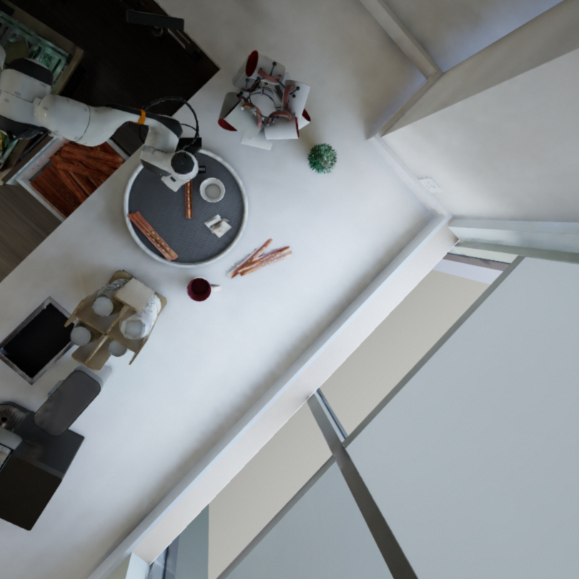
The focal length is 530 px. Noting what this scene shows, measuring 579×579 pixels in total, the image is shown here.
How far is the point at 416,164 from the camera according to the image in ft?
6.360

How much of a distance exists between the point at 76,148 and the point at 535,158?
1.637 metres

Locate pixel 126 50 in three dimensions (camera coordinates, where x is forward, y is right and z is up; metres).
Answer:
(2.724, -0.831, 1.226)

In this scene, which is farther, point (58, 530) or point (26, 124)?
point (58, 530)

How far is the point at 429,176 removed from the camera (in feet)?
6.312

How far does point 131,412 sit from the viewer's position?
6.962 feet

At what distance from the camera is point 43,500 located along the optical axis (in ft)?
5.882

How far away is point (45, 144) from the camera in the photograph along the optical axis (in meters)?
1.983

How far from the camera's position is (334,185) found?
2.108 m

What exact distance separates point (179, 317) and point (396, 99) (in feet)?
4.018

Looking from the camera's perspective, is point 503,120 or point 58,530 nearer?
point 503,120

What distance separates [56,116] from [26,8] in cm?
166.6

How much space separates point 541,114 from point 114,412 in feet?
5.872

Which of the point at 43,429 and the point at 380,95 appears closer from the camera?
the point at 43,429

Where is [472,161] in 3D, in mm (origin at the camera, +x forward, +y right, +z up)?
(1558, 551, 386)

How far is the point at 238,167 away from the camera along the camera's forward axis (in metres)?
2.045

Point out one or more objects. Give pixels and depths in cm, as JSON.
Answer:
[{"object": "dark grey container", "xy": [86, 387], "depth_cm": 186.8}, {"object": "coffee machine", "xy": [27, 454], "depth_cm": 180.3}]

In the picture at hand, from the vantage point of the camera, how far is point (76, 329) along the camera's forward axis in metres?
1.629
